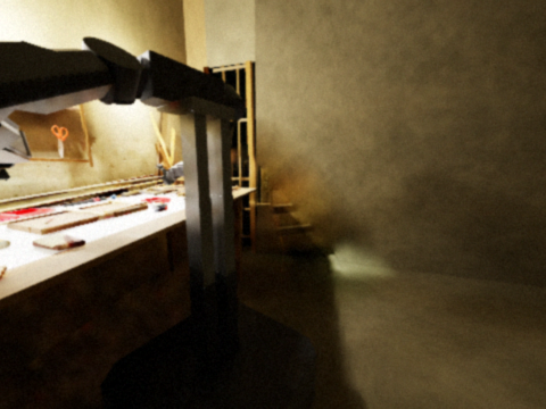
### From where this photo was taken, how far away is the light brown board at <55, 226>? (in metres) No need to be exact.
0.7

### Am I right that the point at <299, 309> is closer to the camera than the point at <331, 140>, or not? (Y/N)
Y

### How far away from the viewer does the point at <6, 48> sit? (in metres) No need to be exact.
0.3

